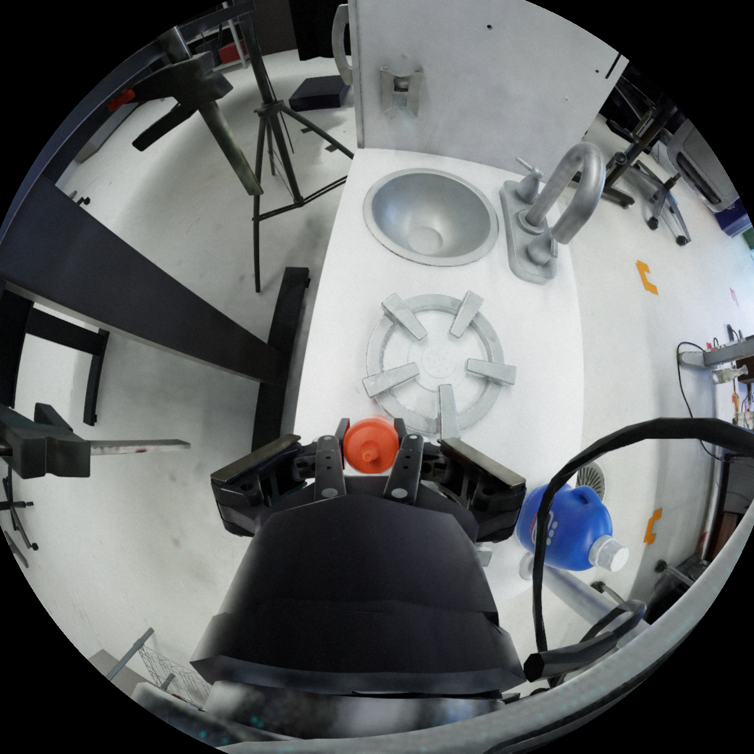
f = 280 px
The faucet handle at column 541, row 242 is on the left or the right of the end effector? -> right
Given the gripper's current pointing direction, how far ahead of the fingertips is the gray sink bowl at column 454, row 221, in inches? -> 7.3
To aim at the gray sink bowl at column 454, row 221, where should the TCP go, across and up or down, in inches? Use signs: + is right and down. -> (4.4, -8.7)
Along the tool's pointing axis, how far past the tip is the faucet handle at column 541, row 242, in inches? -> 2.7
